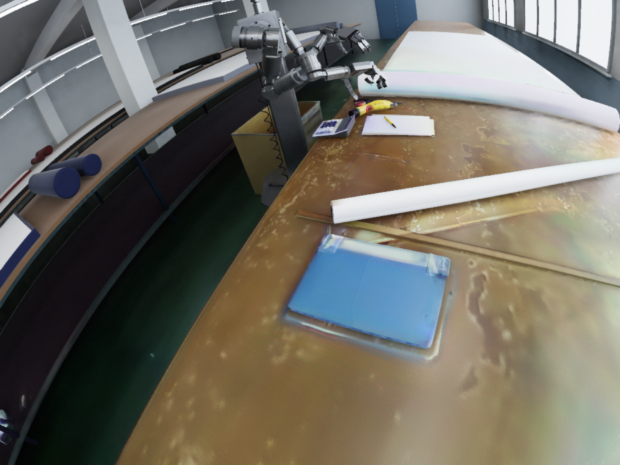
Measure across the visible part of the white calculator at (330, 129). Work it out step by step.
Real size ≈ 17.6 cm
Opposite edges: (313, 133), (353, 125)
Size in the image = √((353 - 313)² + (133 - 125)²) = 41 px
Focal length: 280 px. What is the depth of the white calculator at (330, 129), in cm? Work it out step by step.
Distance from the camera = focal length × real size / size in the image = 280 × 17.6 / 41 = 120.2 cm
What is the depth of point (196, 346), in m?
0.558
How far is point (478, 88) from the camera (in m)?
1.096
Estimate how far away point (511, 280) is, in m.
0.505
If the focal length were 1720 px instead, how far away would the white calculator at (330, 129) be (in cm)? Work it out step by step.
Distance from the camera = focal length × real size / size in the image = 1720 × 17.6 / 41 = 738.3 cm
